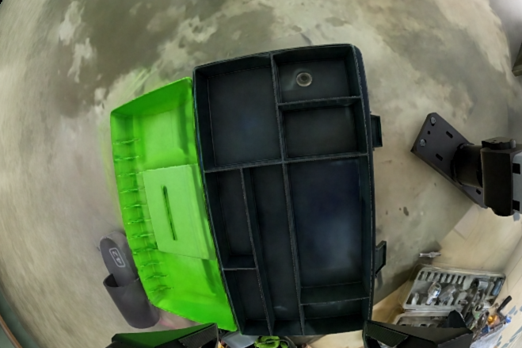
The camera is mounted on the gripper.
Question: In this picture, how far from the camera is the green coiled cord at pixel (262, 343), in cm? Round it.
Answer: 38

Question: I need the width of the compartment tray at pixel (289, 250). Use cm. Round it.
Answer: 19

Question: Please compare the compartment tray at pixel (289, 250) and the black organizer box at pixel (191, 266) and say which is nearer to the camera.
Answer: compartment tray

